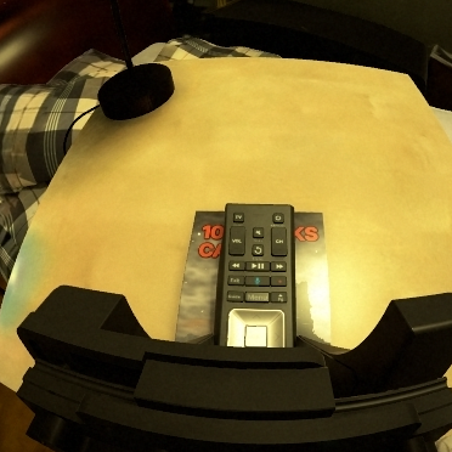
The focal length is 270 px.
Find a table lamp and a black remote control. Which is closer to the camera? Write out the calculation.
Table lamp: pixel (114, 95), depth ≈ 33.7 cm
Black remote control: pixel (244, 261), depth ≈ 16.7 cm
Depths: 16.7 < 33.7
Closer to the camera: black remote control
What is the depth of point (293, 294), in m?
0.157
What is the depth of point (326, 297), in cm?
17.8
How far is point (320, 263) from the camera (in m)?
0.193
